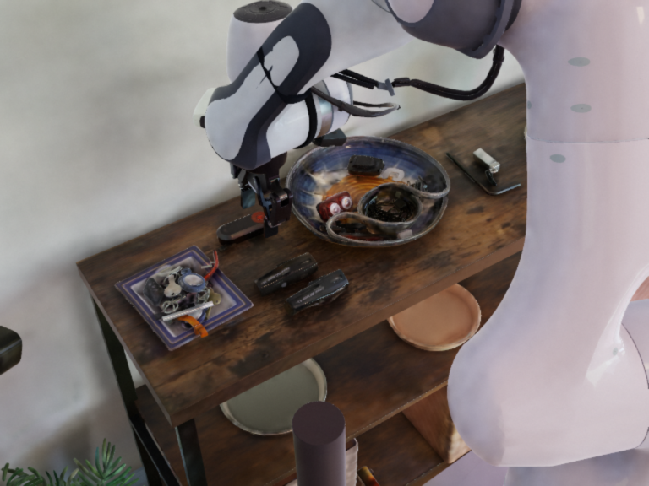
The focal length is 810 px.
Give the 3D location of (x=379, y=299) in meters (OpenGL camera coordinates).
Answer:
(0.085, -0.086, -1.233)

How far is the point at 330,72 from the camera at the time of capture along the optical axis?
2.574 ft

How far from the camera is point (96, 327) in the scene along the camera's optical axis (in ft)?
4.62

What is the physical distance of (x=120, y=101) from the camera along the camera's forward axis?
1.17 meters

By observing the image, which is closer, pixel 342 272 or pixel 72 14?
pixel 72 14

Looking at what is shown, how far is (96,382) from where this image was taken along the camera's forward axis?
1.49 m

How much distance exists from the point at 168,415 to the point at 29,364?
16.04 inches

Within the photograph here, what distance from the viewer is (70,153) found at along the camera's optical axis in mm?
1176

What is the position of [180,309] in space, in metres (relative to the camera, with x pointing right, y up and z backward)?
(-0.211, -0.097, -1.184)

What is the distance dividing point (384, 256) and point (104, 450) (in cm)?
60.5

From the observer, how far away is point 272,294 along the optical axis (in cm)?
124.0

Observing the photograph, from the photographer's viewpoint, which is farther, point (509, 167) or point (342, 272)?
point (509, 167)

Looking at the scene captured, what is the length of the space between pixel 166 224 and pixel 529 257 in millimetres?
875

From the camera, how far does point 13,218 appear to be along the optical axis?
118.6 centimetres

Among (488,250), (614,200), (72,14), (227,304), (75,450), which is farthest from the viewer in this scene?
(75,450)

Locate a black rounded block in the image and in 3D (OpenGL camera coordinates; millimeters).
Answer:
(224, 234), at (-162, 14, -1305)

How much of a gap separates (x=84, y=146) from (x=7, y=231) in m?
0.17

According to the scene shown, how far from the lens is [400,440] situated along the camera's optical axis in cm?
181.9
